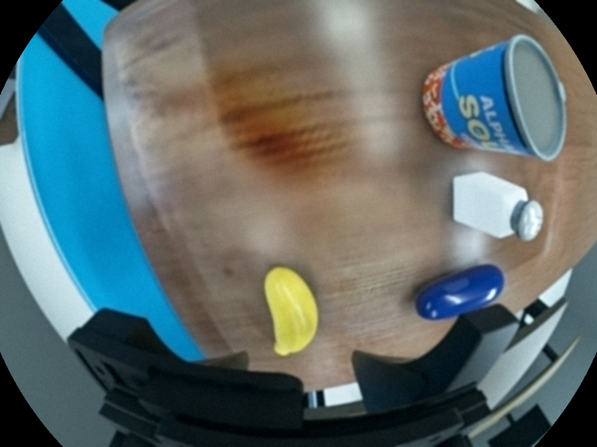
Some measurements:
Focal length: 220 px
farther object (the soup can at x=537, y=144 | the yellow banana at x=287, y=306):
yellow banana
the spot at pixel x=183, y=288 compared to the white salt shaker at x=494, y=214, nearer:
white salt shaker at x=494, y=214
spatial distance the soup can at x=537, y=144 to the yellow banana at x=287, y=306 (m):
0.182
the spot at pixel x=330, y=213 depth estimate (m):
0.156
